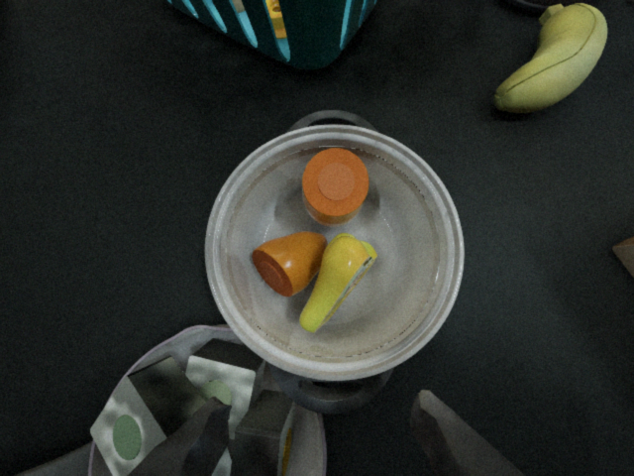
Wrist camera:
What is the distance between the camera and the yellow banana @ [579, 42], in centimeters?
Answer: 13.6 centimetres.
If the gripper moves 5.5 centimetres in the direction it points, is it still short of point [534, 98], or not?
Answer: Yes.
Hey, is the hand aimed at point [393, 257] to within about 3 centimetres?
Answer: No.
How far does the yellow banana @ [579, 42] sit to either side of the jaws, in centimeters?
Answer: 16.8 centimetres right.
